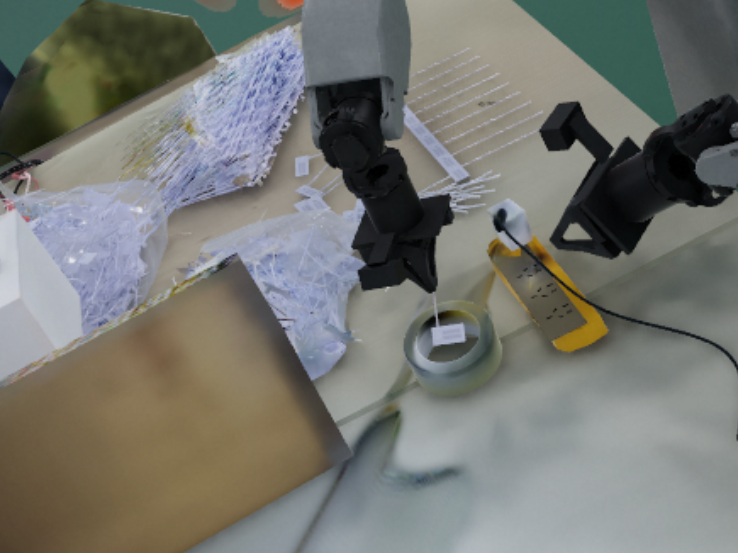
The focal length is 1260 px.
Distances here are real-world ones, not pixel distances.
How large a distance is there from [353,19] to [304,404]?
0.40m

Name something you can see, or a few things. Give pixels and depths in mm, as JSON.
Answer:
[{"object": "brown board", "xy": [50, 496], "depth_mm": 1284}, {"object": "tape roll", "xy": [416, 346], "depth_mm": 1417}]

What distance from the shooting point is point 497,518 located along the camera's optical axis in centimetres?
124.8

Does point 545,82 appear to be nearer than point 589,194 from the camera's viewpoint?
No

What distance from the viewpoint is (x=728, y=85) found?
55.69 inches

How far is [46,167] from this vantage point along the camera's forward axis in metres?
2.27

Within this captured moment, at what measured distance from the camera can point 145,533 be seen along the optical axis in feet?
4.42

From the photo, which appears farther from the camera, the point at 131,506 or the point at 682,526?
the point at 131,506

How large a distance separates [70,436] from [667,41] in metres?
0.82

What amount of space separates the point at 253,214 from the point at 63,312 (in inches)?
18.10

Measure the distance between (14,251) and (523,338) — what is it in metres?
0.58

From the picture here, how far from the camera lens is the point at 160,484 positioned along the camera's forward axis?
4.345ft

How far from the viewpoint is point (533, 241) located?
4.935ft

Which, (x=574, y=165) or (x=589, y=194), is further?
(x=574, y=165)

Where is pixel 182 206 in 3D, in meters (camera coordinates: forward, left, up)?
(1.963, 0.290, 0.109)

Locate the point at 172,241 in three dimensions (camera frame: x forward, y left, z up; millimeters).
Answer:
(1896, 295, 52)

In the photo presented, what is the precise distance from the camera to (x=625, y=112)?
5.582ft

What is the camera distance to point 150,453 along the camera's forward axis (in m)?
1.30
